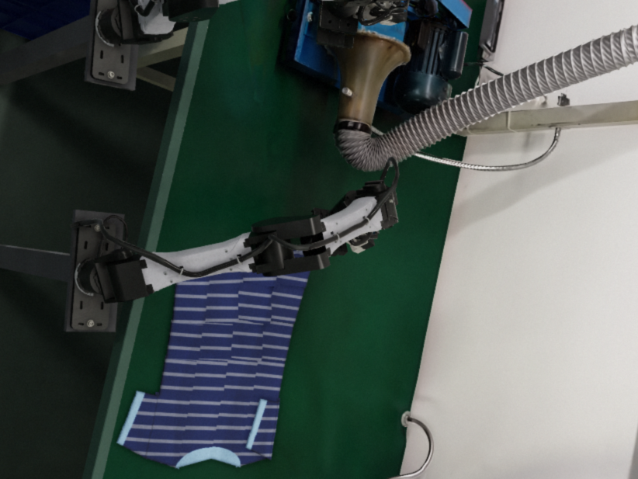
**Question:** More than 2.4 m between the camera and the grey ribbed extraction duct located at 362,157?
**Answer:** Nope.

**Question:** Between the spot at 402,99 and the spot at 349,40, what's the distance? Tell me briefly.
**Answer:** About 0.47 m.

**Question:** Work out how far the brown extraction funnel located at 370,54 is from the camera's viewpoint. Tell me briefly.
**Answer:** Roughly 1.69 m.

**Question:** camera to the spot at 116,265 distance pls
Tell me briefly.
**Answer:** Somewhere near 1.44 m.

**Question:** How far away from the viewer does the spot at 349,40 sit? Tell me briefly.
**Answer:** 1.43 m.

**Question:** Depth estimate for the spot at 405,164, please. Tell me briefly.
**Answer:** Around 2.02 m.

**Question:** Let me know the depth of the spot at 96,114. Answer in a sentence.
**Answer:** The spot at 96,114 sits about 2.35 m away.

